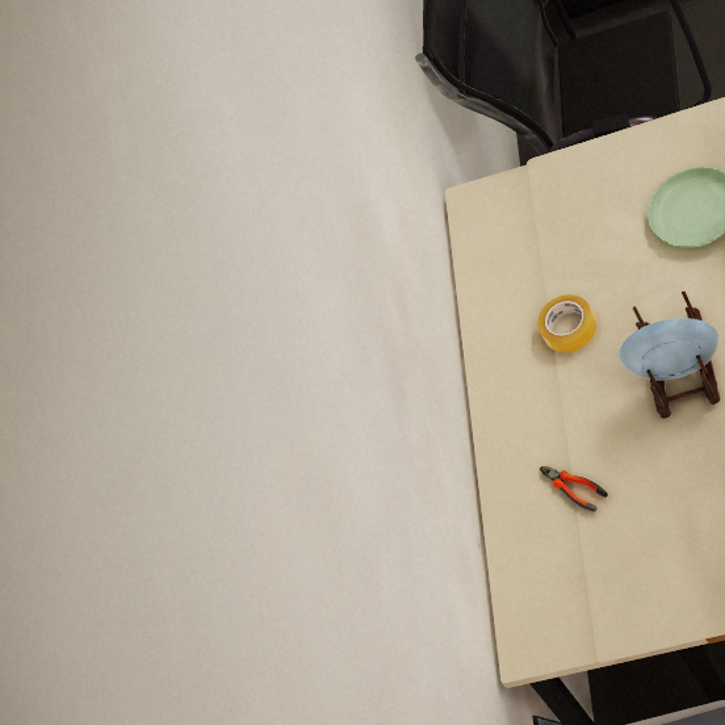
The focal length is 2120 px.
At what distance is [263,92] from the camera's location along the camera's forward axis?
352.9 centimetres

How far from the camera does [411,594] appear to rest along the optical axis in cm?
358.8

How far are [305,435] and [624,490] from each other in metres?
0.998

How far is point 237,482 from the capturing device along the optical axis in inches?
115.33

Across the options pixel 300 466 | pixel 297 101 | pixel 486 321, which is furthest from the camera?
pixel 486 321

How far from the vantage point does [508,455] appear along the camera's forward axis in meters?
4.194

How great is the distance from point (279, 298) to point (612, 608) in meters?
1.028

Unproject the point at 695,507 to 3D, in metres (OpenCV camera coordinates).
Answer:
(0.625, 0.273, 3.983)

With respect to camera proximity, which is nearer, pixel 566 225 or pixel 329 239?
pixel 329 239

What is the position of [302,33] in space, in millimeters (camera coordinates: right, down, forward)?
(-109, -599, 3864)

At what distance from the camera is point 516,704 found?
4070 millimetres

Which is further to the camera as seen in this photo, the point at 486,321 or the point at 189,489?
the point at 486,321

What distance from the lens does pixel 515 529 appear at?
13.463 feet

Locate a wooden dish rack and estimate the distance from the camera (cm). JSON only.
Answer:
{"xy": [715, 398], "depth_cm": 406.3}

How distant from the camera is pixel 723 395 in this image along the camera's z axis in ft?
13.389

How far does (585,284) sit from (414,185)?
0.407 m

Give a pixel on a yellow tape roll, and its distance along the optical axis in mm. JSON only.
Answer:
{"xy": [578, 334], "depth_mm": 4225}

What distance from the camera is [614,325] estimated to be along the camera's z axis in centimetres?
425.5

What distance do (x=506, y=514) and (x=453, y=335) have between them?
0.437 metres

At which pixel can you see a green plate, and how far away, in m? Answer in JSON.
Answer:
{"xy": [698, 208], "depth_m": 4.314}

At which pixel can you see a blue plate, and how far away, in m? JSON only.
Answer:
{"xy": [665, 348], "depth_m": 4.007}
